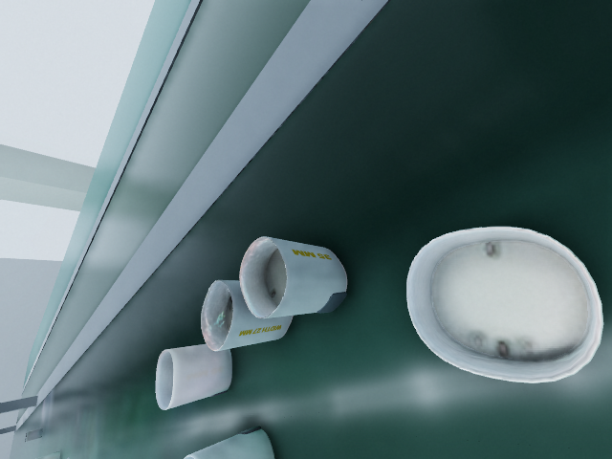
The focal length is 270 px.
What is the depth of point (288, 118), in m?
0.164
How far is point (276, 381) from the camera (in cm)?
13.6
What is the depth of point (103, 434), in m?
0.344
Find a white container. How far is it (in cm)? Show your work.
Location: (543, 329)
Endpoints: (504, 226), (504, 380)
Apparent size = 380 - 226 = 154 px
True size ≈ 2.8 cm
Distance = focal length · true size / apparent size = 270 · 2.8 / 154 = 4.9 cm
